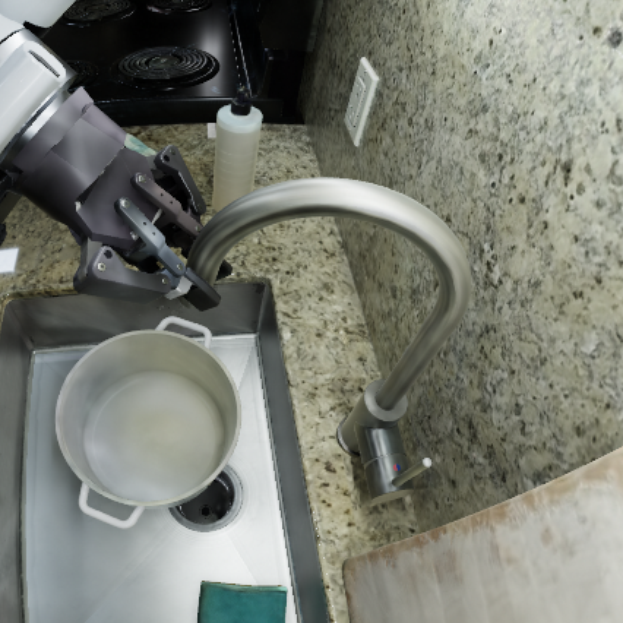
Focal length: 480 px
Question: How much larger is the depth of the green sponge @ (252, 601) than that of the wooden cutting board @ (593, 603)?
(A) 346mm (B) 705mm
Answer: (A) 346mm

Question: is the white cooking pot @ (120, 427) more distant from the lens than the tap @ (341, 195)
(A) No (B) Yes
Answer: (B) Yes

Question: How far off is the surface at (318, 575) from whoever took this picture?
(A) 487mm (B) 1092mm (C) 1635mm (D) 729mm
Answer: (A) 487mm

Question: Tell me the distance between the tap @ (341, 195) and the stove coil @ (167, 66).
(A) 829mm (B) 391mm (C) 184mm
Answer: (A) 829mm

